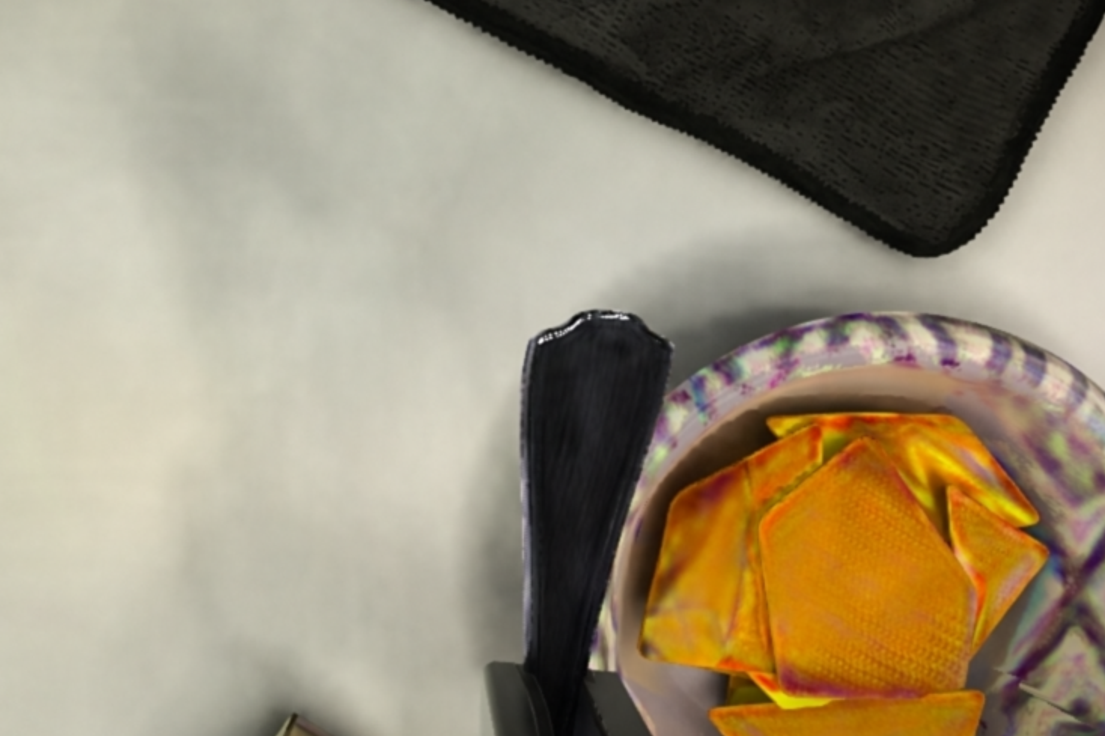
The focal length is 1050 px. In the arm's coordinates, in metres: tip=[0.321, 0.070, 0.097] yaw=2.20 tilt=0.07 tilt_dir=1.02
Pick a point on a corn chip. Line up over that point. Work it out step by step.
Corn chip: pixel (693, 601)
Going straight down, the gripper lands at: (469, 488)
Offset right in the picture ≈ 0.055 m
Offset up in the picture ≈ -0.018 m
Picture right, in the arm's axes = (cos(yaw), sin(yaw)) = (cos(2.20), sin(2.20)) = (-0.589, 0.808)
Picture up, in the arm's axes = (-sin(yaw), cos(yaw)) = (-0.808, -0.589)
Move = offset right * picture right + offset up * picture up = 0.055 * (-0.589, 0.808) + (-0.018) * (-0.808, -0.589) = (-0.018, 0.055) m
Target = tip + move = (0.321, 0.070) + (-0.018, 0.055) = (0.303, 0.125) m
Distance to move = sqrt((-0.018)^2 + 0.055^2) = 0.058 m
Lined up before moving (within 0.02 m)? 0.058 >= 0.02, so no
